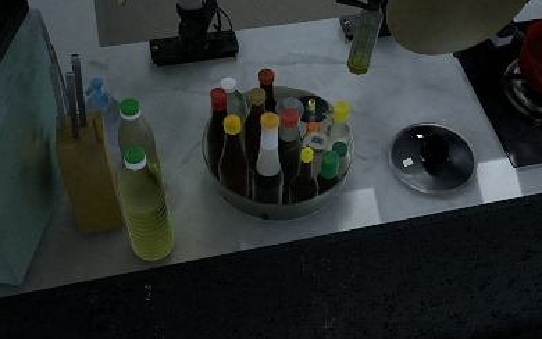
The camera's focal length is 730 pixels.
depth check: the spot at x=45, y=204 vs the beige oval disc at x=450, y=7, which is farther the spot at x=45, y=204
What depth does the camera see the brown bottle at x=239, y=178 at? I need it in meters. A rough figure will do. ~1.4 metres
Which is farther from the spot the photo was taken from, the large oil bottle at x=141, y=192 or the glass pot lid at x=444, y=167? the glass pot lid
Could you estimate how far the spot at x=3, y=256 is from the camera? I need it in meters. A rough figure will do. ~1.3 metres
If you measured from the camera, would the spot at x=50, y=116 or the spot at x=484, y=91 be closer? the spot at x=50, y=116
